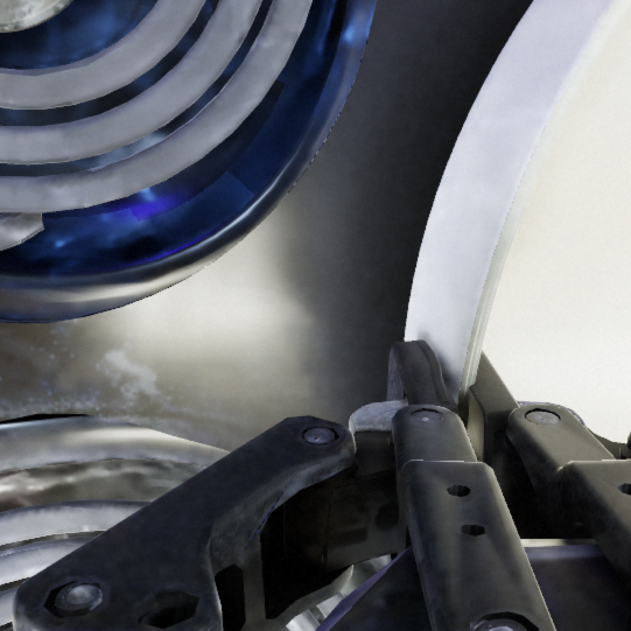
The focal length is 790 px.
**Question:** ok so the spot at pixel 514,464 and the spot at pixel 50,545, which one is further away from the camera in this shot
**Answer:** spot at pixel 50,545

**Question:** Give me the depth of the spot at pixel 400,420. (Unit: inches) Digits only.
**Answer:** 5.1

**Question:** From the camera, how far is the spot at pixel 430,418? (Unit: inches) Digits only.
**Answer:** 5.1

